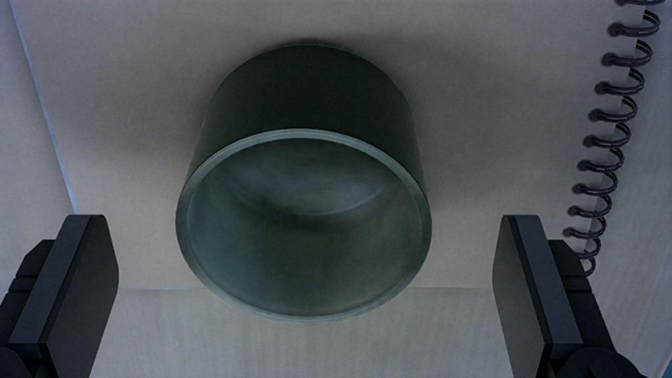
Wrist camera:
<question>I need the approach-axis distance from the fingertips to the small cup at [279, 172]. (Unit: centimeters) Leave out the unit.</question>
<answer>3.0</answer>
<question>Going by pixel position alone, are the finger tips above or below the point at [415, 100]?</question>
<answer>Below</answer>
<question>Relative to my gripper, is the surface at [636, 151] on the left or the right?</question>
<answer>right</answer>
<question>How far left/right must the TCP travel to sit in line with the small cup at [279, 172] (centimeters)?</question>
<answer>left by 0.8</answer>
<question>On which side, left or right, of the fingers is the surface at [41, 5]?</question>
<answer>left</answer>
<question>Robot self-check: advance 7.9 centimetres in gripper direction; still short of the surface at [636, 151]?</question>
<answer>Nope</answer>
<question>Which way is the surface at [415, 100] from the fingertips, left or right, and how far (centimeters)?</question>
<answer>right by 2.7</answer>
